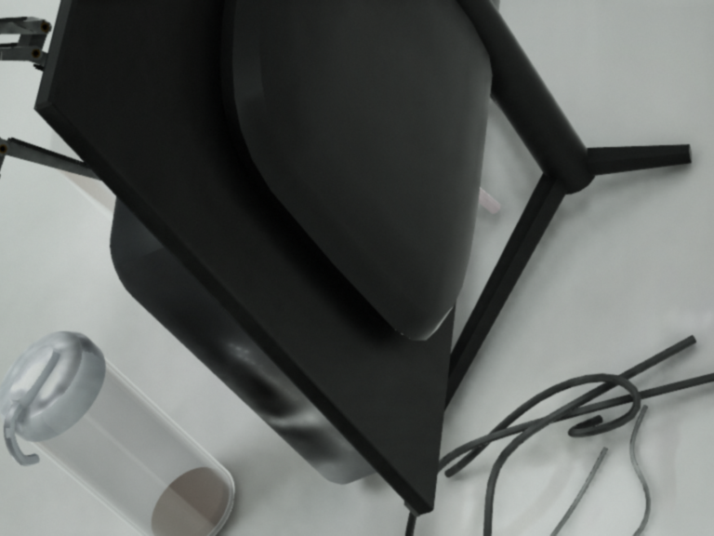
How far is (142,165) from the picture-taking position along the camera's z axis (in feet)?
4.54

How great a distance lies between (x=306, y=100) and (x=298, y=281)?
96mm

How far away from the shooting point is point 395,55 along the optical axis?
157.3cm

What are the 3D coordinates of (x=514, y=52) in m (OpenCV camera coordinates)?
(0.096, -0.131, 1.706)

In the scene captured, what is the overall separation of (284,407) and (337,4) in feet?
0.93

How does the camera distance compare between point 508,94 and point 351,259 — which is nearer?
point 351,259

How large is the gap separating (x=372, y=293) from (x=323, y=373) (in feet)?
0.19

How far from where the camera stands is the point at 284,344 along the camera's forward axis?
4.773 ft

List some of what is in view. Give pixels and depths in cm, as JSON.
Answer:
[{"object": "black monitor", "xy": [218, 116], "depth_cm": 146.3}, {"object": "clear tumbler", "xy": [135, 434], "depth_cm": 176.3}]

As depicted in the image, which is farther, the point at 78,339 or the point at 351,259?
the point at 78,339

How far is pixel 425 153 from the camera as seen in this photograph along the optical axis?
5.162ft

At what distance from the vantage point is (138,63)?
4.618 feet

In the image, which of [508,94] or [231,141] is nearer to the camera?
[231,141]

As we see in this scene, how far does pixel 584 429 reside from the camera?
64.88 inches

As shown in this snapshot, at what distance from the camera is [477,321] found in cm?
176.1

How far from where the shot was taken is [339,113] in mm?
1502

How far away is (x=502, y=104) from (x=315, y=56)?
261mm

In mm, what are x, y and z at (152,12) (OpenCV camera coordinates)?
(-105, -131, 1433)
